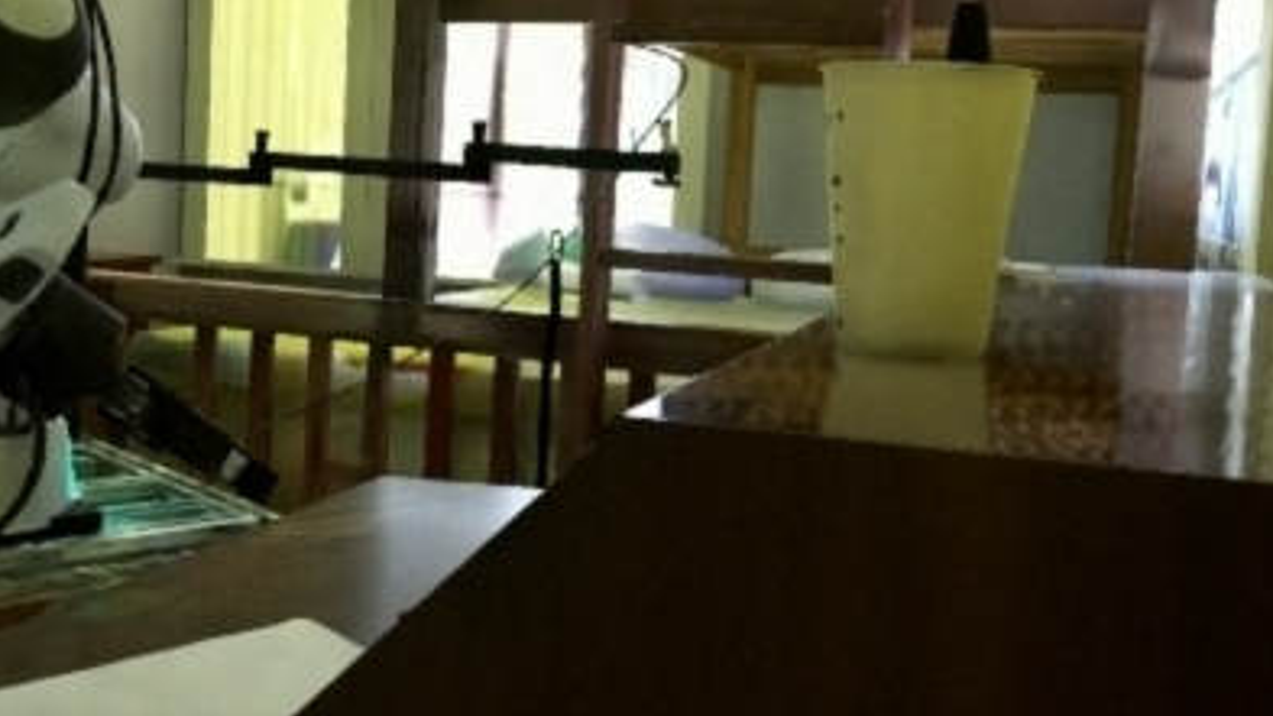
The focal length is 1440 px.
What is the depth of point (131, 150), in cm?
128.1
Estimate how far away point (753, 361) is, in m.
0.53
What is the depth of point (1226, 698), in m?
0.35
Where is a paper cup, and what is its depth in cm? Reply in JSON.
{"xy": [911, 247], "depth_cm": 54.9}
